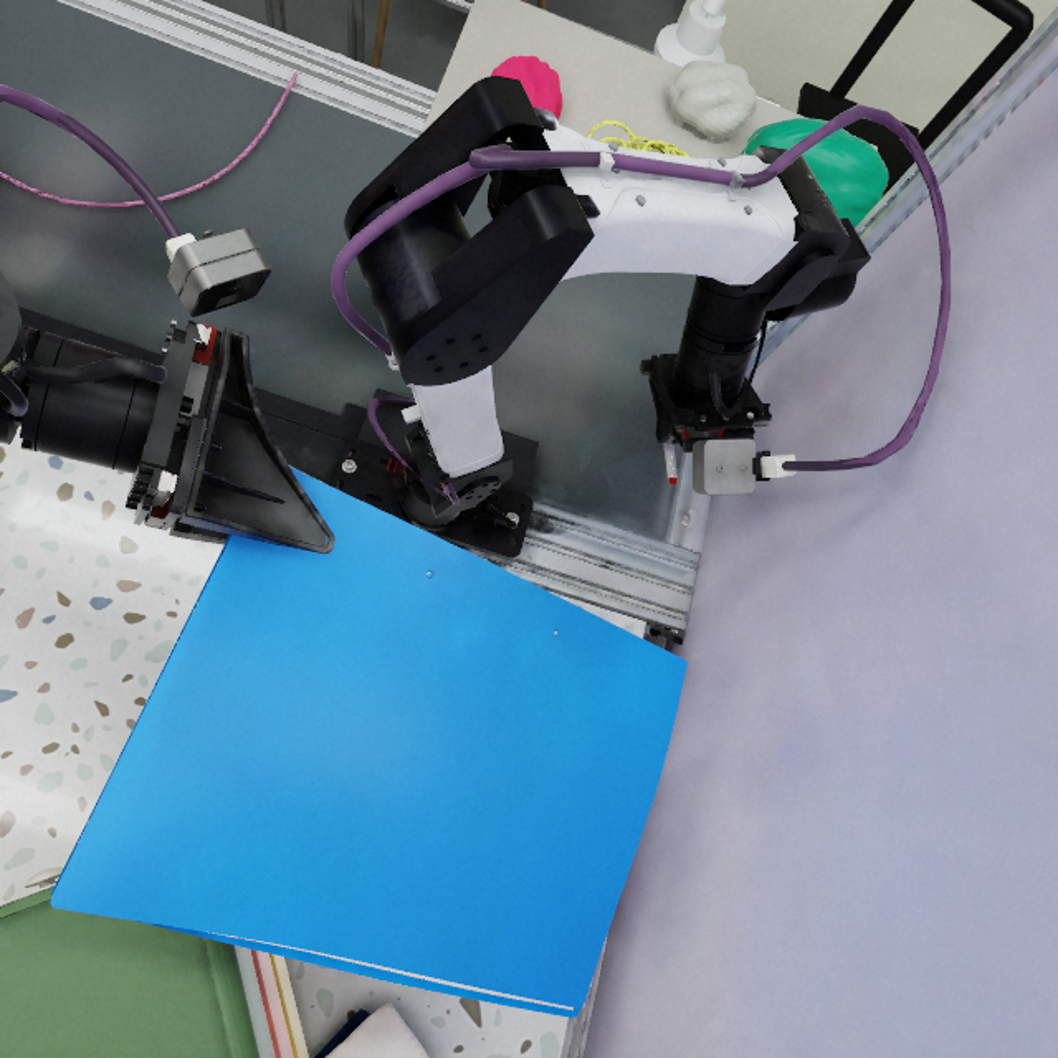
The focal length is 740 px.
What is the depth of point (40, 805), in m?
0.612
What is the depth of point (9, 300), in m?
0.272
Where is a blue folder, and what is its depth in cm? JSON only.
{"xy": [255, 776], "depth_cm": 37.9}
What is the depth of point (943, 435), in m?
0.474
